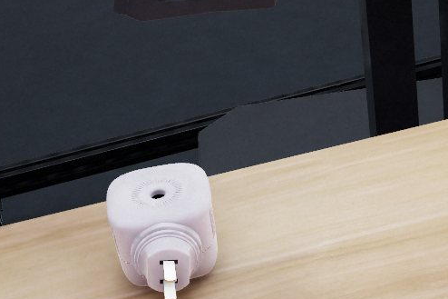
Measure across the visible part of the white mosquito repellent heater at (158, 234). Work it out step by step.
Real span: about 5.6 cm
Edges: (114, 242), (214, 225)
Apparent span = sqrt((214 - 114)^2 + (242 - 225)^2) = 101 px
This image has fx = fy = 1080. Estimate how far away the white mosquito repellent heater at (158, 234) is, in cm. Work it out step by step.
Distance from the camera = focal length * real span / apparent span = 1080 * 5.6 / 101 = 59.9 cm
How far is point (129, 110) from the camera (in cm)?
218.1
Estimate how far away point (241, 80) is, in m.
2.222
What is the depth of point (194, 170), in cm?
62.1
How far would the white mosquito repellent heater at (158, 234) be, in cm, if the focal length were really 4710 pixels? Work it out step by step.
Distance from the camera = focal length * real span / apparent span = 4710 * 5.6 / 101 = 261.1 cm
